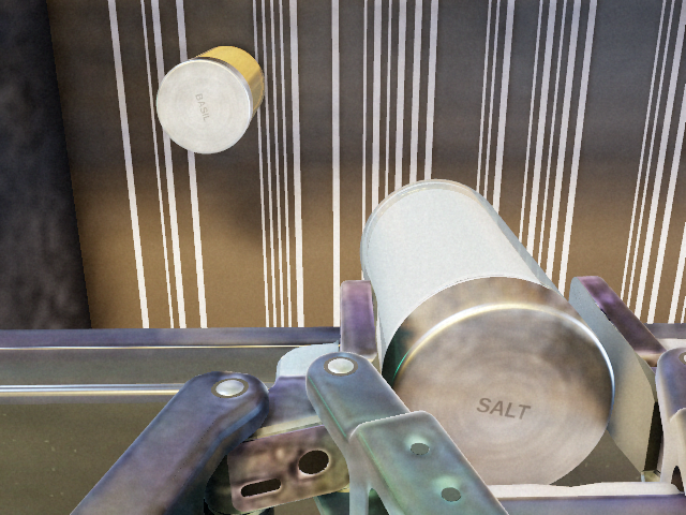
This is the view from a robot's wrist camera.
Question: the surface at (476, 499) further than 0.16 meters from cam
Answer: No.

